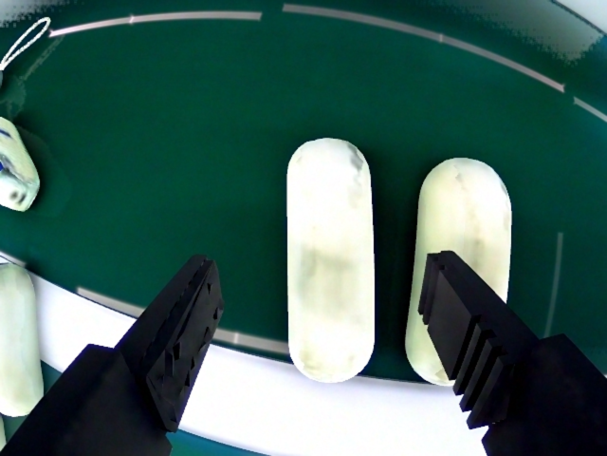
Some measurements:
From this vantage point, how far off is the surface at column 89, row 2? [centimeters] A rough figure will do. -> 17 centimeters
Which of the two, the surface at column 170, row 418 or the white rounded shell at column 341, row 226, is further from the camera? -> The white rounded shell at column 341, row 226
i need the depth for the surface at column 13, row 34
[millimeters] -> 170 millimeters
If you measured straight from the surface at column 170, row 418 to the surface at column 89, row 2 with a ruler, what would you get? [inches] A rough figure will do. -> 12 inches
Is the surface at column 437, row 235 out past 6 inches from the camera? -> No
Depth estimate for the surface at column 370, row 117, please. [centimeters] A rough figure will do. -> 14 centimeters
